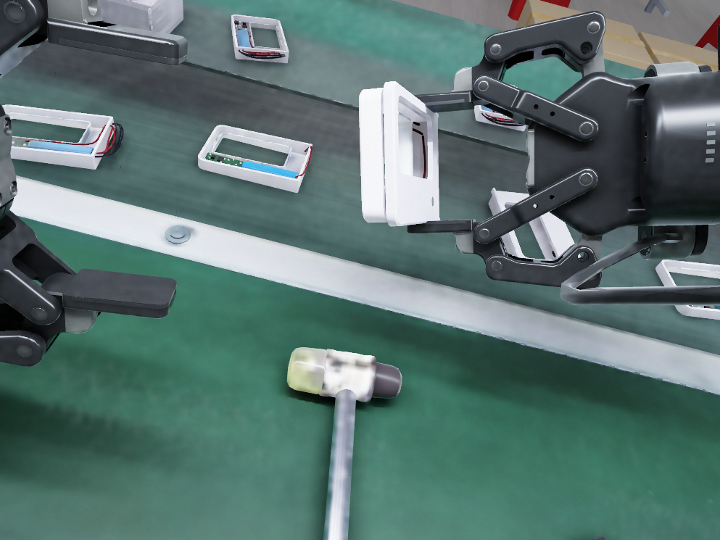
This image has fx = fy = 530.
farther from camera (the mallet at <341, 384> vs the white housing at <231, 167>)	white housing
farther from camera (the point at <32, 230> vs the point at <56, 475>)	point at <56, 475>
farther from camera (the point at <386, 16> vs the point at <558, 272>)	point at <386, 16>
farther from camera (the point at <541, 305> vs the point at <122, 258>)	point at <541, 305>
the point at <268, 100> z distance from camera (centimetres)	59.6
the point at <122, 258> to the mallet at <341, 384> dist (centimetres)	19.6
